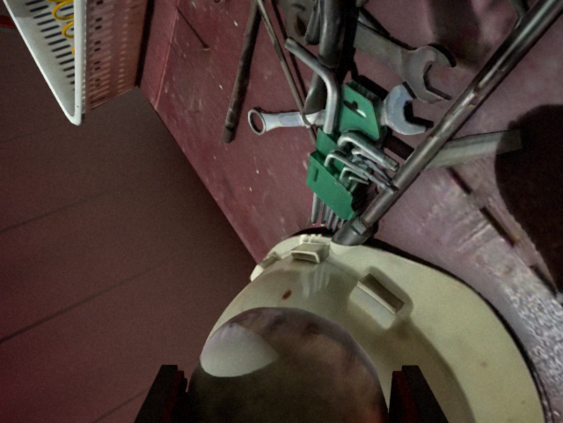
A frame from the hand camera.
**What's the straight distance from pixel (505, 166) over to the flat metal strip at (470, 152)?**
1.9 centimetres

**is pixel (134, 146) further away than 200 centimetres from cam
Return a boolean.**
false

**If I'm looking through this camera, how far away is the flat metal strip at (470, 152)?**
25.1 centimetres

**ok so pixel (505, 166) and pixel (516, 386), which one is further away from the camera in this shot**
pixel (516, 386)

